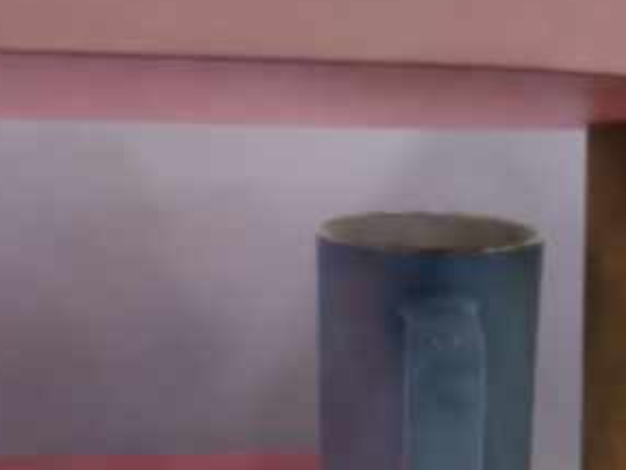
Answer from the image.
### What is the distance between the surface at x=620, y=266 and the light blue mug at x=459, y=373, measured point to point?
57 mm.

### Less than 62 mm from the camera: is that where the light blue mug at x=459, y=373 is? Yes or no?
No.

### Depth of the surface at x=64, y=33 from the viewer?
51 mm.

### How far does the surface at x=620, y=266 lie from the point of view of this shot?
119 mm.

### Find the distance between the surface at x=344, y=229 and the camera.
203 mm.

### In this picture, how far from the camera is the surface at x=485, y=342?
143 mm.

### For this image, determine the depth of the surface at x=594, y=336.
130 mm.

